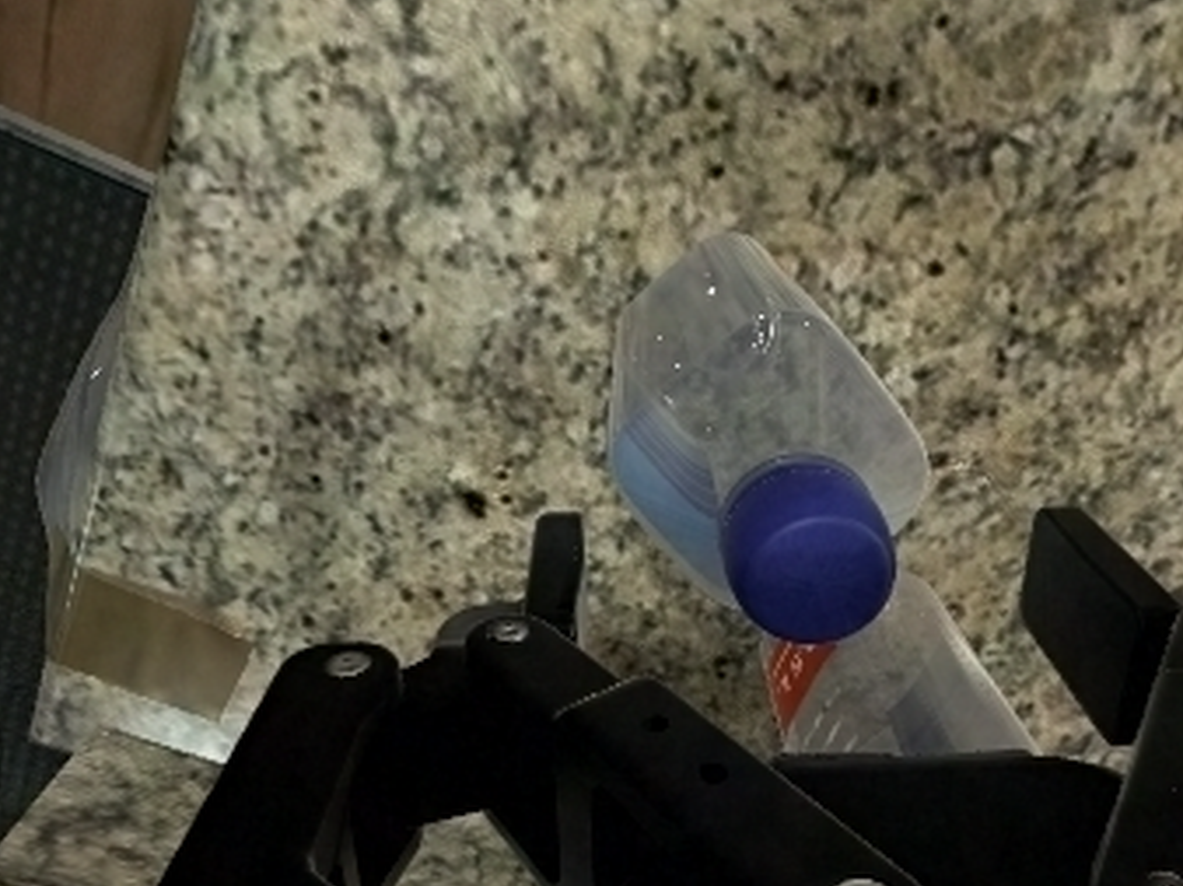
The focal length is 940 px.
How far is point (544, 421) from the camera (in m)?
0.339
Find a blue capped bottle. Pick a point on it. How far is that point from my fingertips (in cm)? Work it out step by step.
Where the fingertips would meet: at (793, 538), depth ≈ 17.1 cm
Blue capped bottle: at (715, 320), depth ≈ 21.5 cm
Forward = object depth − fingertip depth = 21.5 − 17.1 = 4.4 cm
Right of the fingertips ≈ -1.1 cm
Down from the fingertips ≈ -5.0 cm
Straight-line distance = √(forward² + right² + down²) = √(4.4² + (-1.1)² + (-5.0)²) = 6.8 cm
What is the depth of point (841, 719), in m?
0.281
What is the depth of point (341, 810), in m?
0.093
